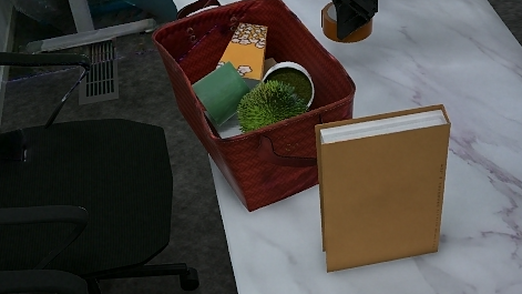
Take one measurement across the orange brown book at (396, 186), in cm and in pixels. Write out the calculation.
True size ≈ 17.4 cm
Opposite edges: (320, 199), (445, 178)
Size in the image = √((445 - 320)² + (199 - 178)²) = 127 px
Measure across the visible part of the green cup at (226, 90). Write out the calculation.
True size ≈ 7.7 cm
Opposite edges: (204, 106), (242, 79)
Size in the image = √((242 - 204)² + (106 - 79)²) = 47 px
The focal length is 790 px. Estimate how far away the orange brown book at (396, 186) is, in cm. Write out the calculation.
Distance from the camera = focal length · true size / size in the image = 790 · 17.4 / 127 = 108.2 cm
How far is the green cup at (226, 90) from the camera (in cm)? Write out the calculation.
Distance from the camera = focal length · true size / size in the image = 790 · 7.7 / 47 = 129.4 cm
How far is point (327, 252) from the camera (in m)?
1.16
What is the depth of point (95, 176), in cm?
183.5
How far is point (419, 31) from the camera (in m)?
1.62
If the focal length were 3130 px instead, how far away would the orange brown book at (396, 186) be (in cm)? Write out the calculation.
Distance from the camera = focal length · true size / size in the image = 3130 · 17.4 / 127 = 428.8 cm
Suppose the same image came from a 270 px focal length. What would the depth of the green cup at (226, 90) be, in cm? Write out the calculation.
Distance from the camera = focal length · true size / size in the image = 270 · 7.7 / 47 = 44.2 cm
